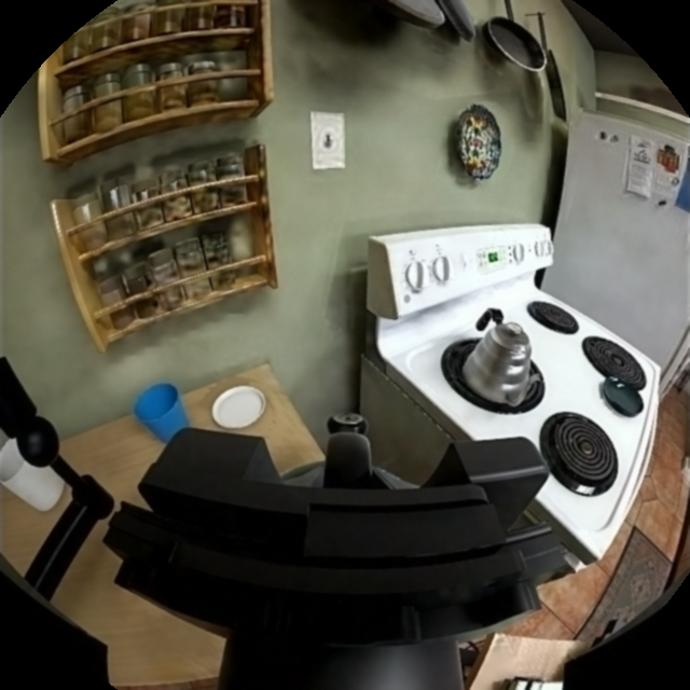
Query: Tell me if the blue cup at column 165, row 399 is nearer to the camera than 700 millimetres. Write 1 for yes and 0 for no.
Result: 1
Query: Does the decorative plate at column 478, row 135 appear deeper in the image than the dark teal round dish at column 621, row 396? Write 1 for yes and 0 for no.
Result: 1
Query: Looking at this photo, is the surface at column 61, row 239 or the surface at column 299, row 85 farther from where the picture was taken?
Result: The surface at column 299, row 85
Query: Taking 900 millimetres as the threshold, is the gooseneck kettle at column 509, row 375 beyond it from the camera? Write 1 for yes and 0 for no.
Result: 0
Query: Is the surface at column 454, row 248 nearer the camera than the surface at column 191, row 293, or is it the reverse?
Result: The surface at column 191, row 293
